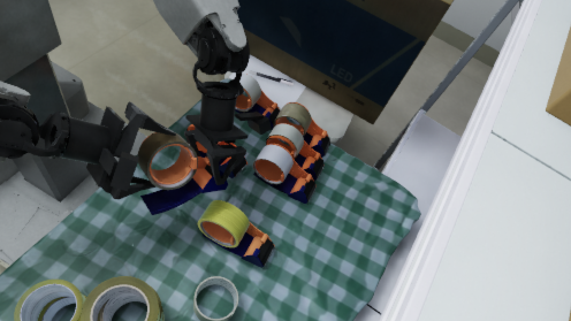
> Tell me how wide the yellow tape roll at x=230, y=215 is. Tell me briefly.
It measures about 91 mm.
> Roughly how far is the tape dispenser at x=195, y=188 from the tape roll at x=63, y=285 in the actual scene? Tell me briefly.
About 259 mm apart.
